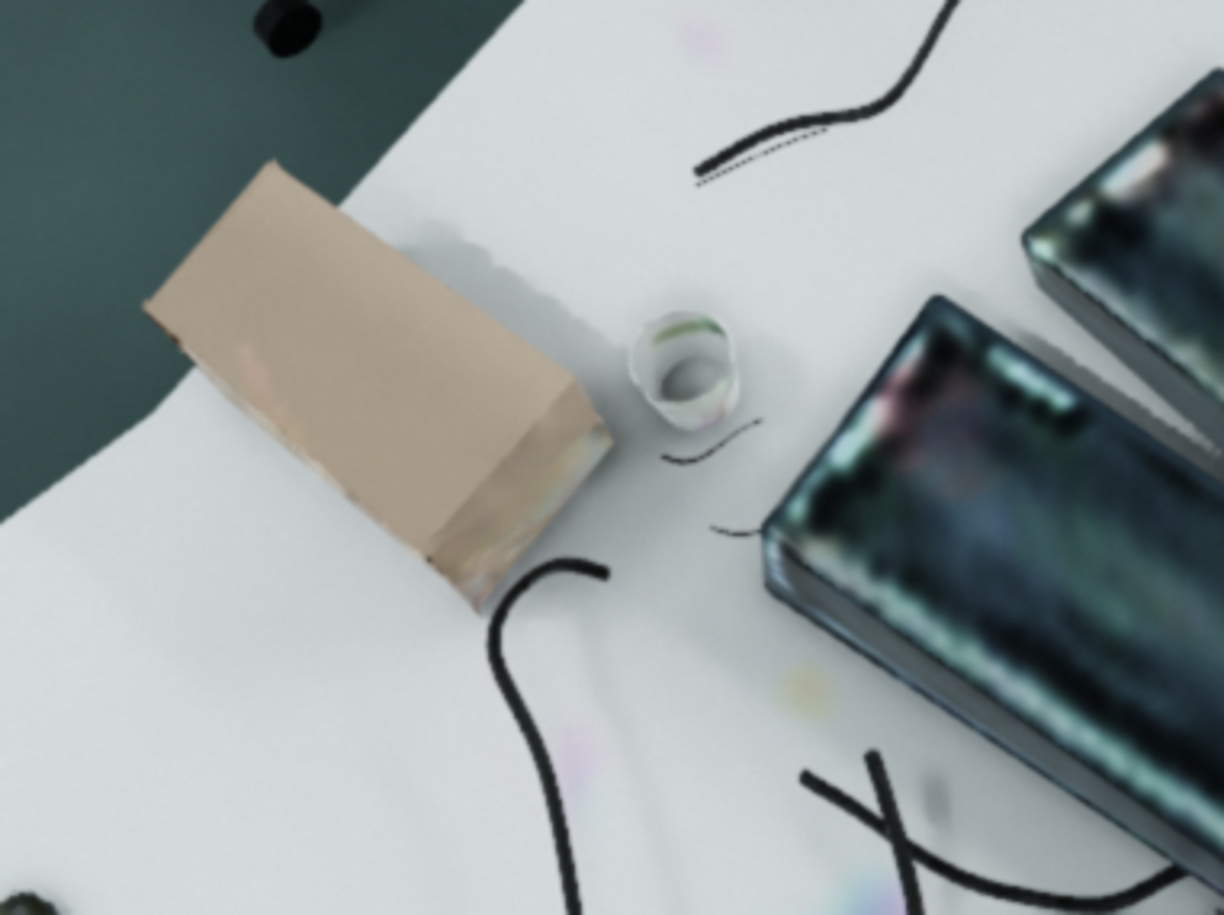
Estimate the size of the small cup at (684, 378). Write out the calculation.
Actual size ≈ 5.2 cm
Edges: (684, 309), (684, 430)
Apparent size = 430 − 309 = 121 px
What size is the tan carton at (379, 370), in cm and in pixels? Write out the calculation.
Actual size ≈ 18.9 cm
Edges: (212, 228), (552, 516)
Apparent size = √((552 − 212)² + (516 − 228)²) = 446 px
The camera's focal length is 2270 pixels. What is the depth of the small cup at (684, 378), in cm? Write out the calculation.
Depth = focal length × actual size ÷ apparent size = 2270 × 5.2 ÷ 121 = 97.6 cm
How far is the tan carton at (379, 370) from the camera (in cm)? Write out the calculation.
Depth = focal length × actual size ÷ apparent size = 2270 × 18.9 ÷ 446 = 96.2 cm
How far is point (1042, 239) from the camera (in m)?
0.944
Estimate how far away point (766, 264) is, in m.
1.022
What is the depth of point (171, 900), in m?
0.932
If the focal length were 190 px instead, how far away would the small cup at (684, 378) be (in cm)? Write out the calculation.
Depth = focal length × actual size ÷ apparent size = 190 × 5.2 ÷ 121 = 8.2 cm
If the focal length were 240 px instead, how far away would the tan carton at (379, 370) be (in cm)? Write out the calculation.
Depth = focal length × actual size ÷ apparent size = 240 × 18.9 ÷ 446 = 10.2 cm
